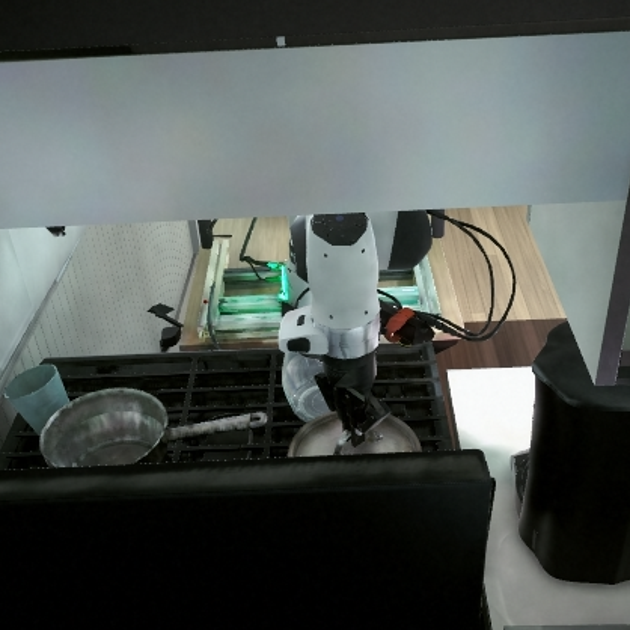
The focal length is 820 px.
> Which one's further back, the stove grate at 85,359 or the surface at 324,247?
The stove grate at 85,359
> Of the two, the metal cooking pan at 106,437 and the surface at 504,602, which one is farther back?
The metal cooking pan at 106,437
> Tell me whether the surface at 467,366 is closer to the camera than the surface at 30,466. Yes or no?
No
> Let me know the depth of the surface at 392,391.
1.50 m
> Is the distance from the camera to the surface at 256,234 greater than the distance to the surface at 36,247? Yes or no?
Yes
> How distant is the surface at 36,247 from the stove grate at 85,359?
0.36 m
